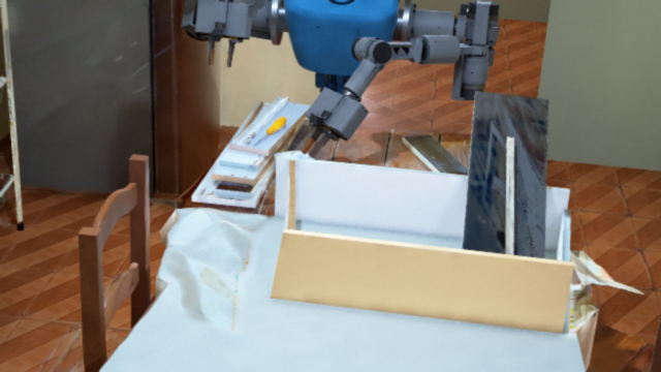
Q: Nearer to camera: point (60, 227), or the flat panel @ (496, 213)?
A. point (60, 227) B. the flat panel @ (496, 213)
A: B
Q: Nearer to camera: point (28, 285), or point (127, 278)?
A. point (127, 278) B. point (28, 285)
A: A
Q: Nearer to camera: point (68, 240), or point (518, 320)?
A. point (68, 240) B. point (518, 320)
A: B
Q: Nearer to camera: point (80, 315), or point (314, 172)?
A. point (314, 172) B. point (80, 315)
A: A
